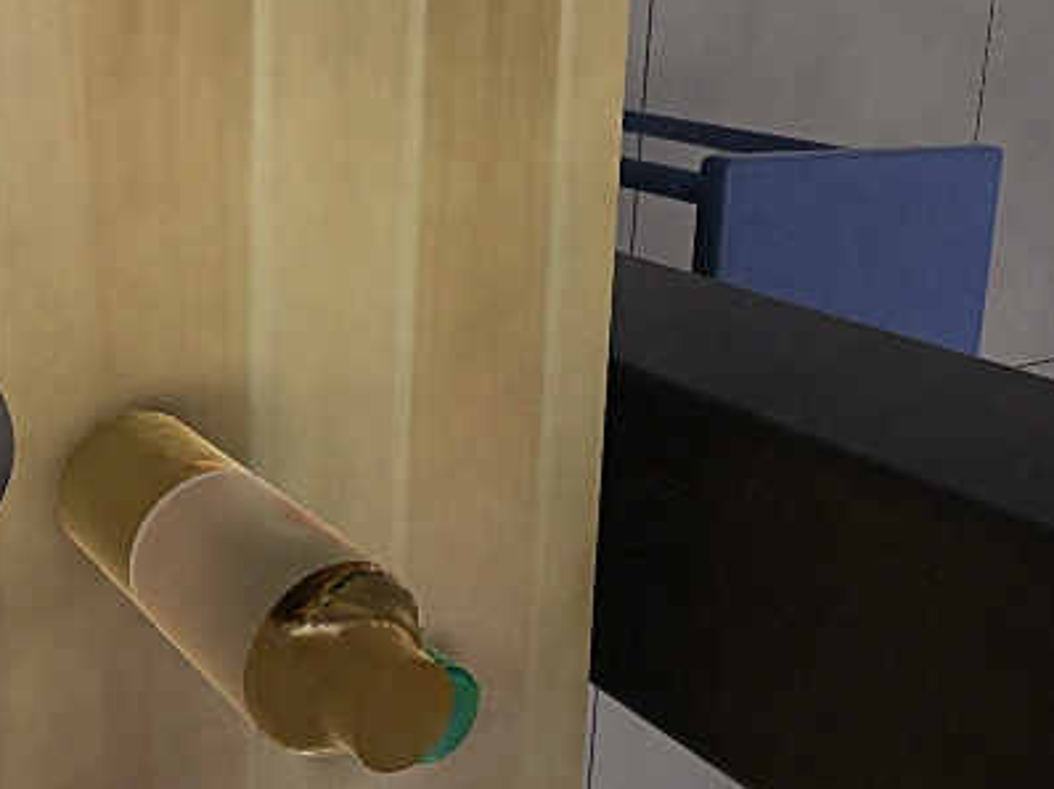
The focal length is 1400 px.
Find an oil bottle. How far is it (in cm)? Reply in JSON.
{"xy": [271, 567], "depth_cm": 31.2}
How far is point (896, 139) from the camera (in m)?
1.756
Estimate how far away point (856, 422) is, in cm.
52.7
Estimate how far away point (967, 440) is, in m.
0.512
